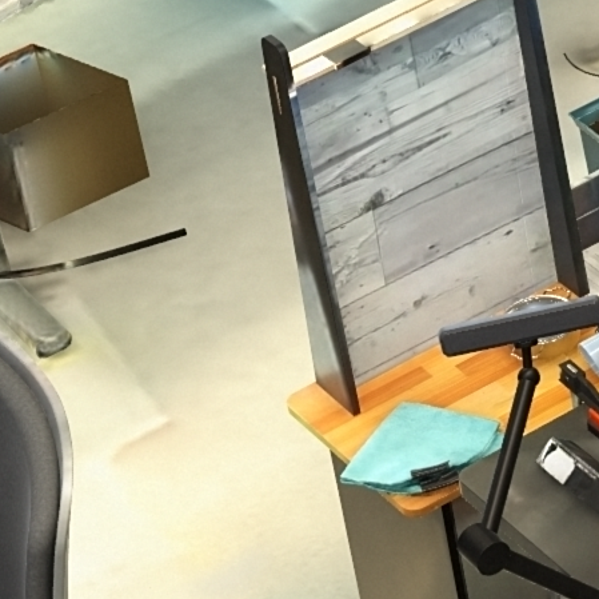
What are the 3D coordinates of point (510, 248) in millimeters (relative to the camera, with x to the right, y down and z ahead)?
(259, -62, 4538)

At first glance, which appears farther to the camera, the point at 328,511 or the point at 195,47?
the point at 195,47

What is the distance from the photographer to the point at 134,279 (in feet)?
18.845

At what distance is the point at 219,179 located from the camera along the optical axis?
19.431ft

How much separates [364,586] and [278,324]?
3.152 feet

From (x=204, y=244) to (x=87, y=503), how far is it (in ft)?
2.026

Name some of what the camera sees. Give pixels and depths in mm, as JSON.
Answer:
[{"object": "turquoise cloth", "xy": [400, 446], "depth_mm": 4376}, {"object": "light blue cup", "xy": [598, 360], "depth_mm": 4391}]

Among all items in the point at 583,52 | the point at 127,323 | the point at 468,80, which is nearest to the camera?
the point at 468,80

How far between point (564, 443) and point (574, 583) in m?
0.333

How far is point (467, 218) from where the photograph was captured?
448.1cm

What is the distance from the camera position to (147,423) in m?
5.450

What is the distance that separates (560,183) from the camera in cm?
447.6

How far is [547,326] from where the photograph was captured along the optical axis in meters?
3.802

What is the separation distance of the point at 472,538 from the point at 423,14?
78.9 cm

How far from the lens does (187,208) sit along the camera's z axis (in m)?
5.872

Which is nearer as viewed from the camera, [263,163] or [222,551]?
[222,551]

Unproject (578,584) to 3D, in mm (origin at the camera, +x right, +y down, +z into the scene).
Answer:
(285, 292, 3778)

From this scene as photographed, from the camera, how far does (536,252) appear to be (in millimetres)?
4564
